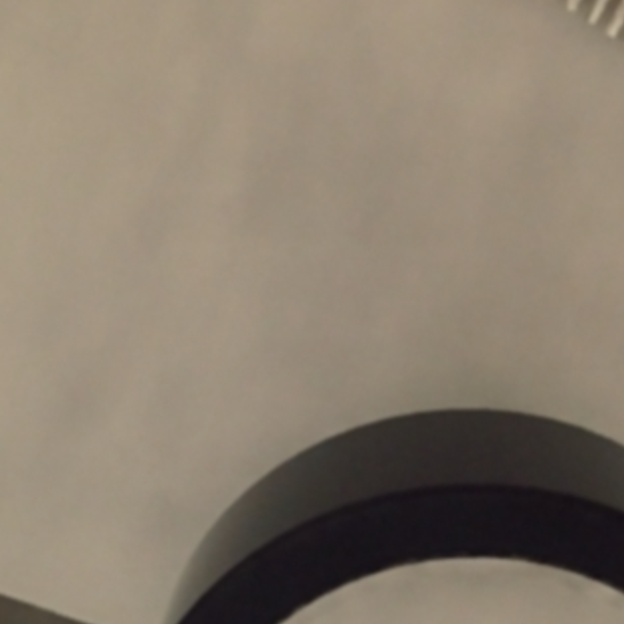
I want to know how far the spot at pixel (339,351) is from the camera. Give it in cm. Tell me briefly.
The camera sees the spot at pixel (339,351) at a depth of 17.0 cm.
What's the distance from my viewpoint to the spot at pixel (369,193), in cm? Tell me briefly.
From the lens, the spot at pixel (369,193) is about 16.4 cm away.
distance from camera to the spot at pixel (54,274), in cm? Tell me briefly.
From the lens, the spot at pixel (54,274) is about 16.9 cm away.
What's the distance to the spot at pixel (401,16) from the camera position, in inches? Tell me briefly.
Relative to the camera, the spot at pixel (401,16) sits at a depth of 6.2 in.
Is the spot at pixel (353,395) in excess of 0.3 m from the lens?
nope
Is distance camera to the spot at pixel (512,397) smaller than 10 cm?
nope
